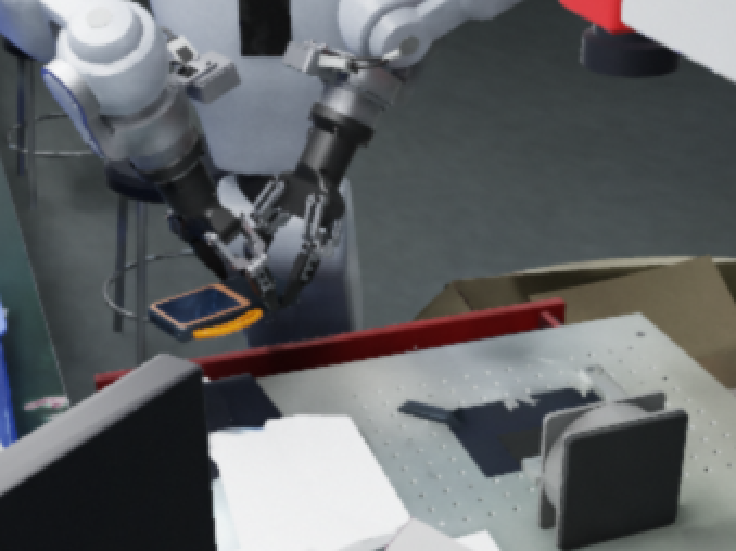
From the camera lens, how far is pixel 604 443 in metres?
1.186

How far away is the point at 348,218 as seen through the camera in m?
1.802

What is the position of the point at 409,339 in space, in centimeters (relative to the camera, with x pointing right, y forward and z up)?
(5.1, 173.0, -8.0)

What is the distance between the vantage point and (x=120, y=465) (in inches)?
29.33

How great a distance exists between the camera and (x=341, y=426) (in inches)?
54.75

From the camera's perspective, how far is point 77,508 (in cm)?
72.2

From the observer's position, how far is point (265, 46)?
1623mm

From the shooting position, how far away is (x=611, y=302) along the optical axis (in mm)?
1997

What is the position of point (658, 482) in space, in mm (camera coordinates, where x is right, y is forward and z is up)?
(257, 1228, -183)

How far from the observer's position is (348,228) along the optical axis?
1803mm

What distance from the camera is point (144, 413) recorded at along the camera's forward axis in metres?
0.753

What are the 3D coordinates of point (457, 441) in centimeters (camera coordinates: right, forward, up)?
(8.9, 139.4, -16.7)

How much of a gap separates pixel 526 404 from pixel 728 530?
0.278 meters
